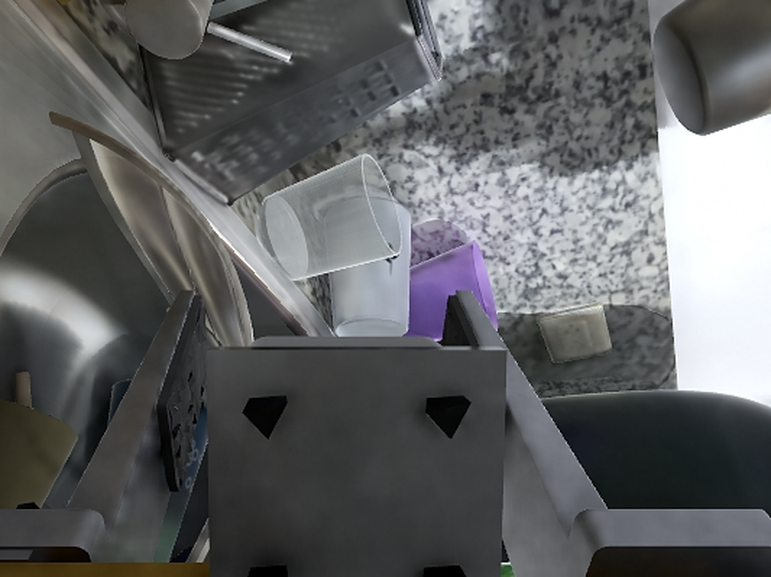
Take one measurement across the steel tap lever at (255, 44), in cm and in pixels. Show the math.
Actual span ≈ 4.5 cm
Edge pixels: (208, 26), (290, 57)
Apparent span = √((290 − 208)² + (57 − 26)²) = 88 px
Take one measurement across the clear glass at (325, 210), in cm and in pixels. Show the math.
Actual span ≈ 7.6 cm
Edge pixels: (315, 175), (343, 268)
Apparent span = √((343 − 315)² + (268 − 175)²) = 97 px
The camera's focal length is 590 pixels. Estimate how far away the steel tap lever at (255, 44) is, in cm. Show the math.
Depth = focal length × actual span / apparent span = 590 × 4.5 / 88 = 30.2 cm
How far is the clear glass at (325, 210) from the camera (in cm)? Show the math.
Depth = focal length × actual span / apparent span = 590 × 7.6 / 97 = 46.2 cm
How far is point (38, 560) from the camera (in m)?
0.079
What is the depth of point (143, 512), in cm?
10.5
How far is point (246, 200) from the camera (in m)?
0.465
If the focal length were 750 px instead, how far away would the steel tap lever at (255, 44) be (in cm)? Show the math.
Depth = focal length × actual span / apparent span = 750 × 4.5 / 88 = 38.4 cm
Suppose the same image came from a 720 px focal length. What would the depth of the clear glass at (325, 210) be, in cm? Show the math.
Depth = focal length × actual span / apparent span = 720 × 7.6 / 97 = 56.4 cm
